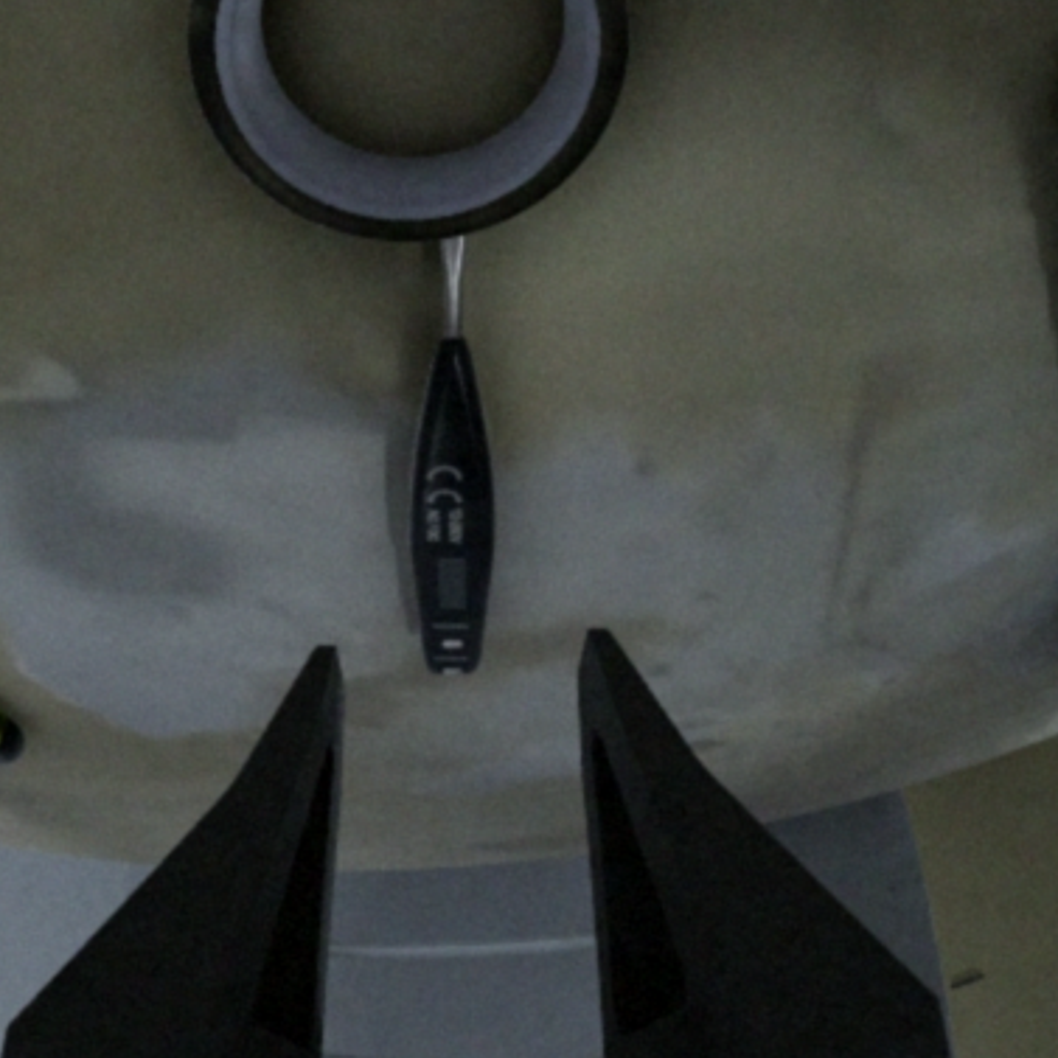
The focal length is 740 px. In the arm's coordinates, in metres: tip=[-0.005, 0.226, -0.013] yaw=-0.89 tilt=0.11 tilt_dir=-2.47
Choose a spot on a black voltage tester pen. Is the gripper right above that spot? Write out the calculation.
Black voltage tester pen: pixel (439, 576)
Spot straight below the gripper: (459, 513)
Offset right in the picture ≈ -0.004 m
Offset up in the picture ≈ -0.021 m
Picture right, in the arm's axes = (cos(yaw), sin(yaw)) = (cos(-0.89), sin(-0.89)) = (0.629, -0.777)
Picture up, in the arm's axes = (-sin(yaw), cos(yaw)) = (0.777, 0.629)
Move = offset right · picture right + offset up · picture up = -0.004 · (0.629, -0.777) + (-0.021) · (0.777, 0.629) = (-0.019, -0.010) m
New position = tip + move = (-0.005, 0.226) + (-0.019, -0.010) = (-0.024, 0.216) m
Length of the move = √((-0.019)² + (-0.010)²) = 0.021 m
Lined up (within 0.02 m)? 0.021 ≥ 0.02, so no
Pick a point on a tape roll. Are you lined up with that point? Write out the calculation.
Tape roll: pixel (298, 150)
Spot straight below the gripper: (459, 513)
Offset right in the picture ≈ -0.022 m
Offset up in the picture ≈ 0.069 m
Picture right, in the arm's axes = (cos(yaw), sin(yaw)) = (cos(-0.89), sin(-0.89)) = (0.629, -0.777)
Picture up, in the arm's axes = (-sin(yaw), cos(yaw)) = (0.777, 0.629)
Move = offset right · picture right + offset up · picture up = -0.022 · (0.629, -0.777) + 0.069 · (0.777, 0.629) = (0.040, 0.060) m
New position = tip + move = (-0.005, 0.226) + (0.040, 0.060) = (0.035, 0.286) m
Length of the move = √(0.040² + 0.060²) = 0.072 m
Lined up (within 0.02 m)? 0.072 ≥ 0.02, so no
